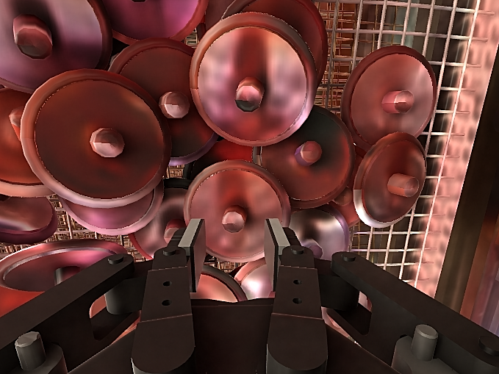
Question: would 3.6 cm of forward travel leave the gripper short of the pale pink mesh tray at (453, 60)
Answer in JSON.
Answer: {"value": true}

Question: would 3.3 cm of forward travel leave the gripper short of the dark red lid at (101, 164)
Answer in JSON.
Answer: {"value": false}

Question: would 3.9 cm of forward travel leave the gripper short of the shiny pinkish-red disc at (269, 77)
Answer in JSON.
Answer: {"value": false}

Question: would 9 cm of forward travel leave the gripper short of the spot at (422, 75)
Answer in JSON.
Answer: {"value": false}

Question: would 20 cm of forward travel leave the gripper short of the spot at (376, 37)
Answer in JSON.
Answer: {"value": false}

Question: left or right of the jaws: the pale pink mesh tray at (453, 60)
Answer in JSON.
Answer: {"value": "right"}

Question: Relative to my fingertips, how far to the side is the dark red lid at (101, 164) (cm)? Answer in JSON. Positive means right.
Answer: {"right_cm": -6.9}

